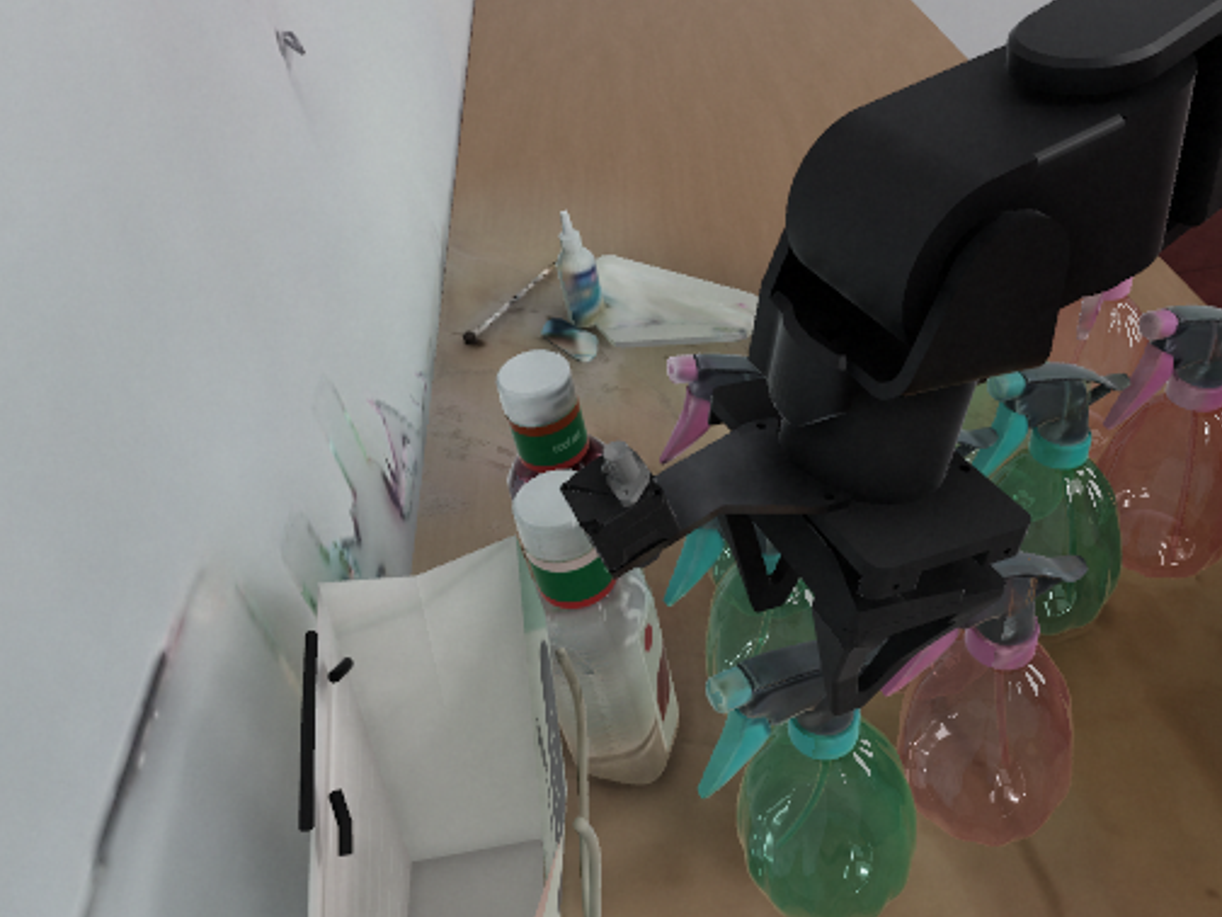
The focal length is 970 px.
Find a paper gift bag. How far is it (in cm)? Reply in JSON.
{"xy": [389, 692], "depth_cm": 42.9}
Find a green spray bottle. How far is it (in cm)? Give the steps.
Location: (801, 811)
Edge pixels: (737, 816), (916, 826)
Apparent size = √((916 − 737)² + (826 − 816)²) = 179 px
Actual size ≈ 8.4 cm
Distance = focal length × actual size ÷ apparent size = 970 × 8.4 ÷ 179 = 45.5 cm
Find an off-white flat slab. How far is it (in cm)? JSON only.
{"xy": [658, 309], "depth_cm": 88.2}
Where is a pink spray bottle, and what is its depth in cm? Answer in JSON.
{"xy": [1177, 483], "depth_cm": 55.4}
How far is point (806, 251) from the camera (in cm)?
29.3
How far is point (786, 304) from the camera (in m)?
0.306
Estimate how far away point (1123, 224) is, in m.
0.279
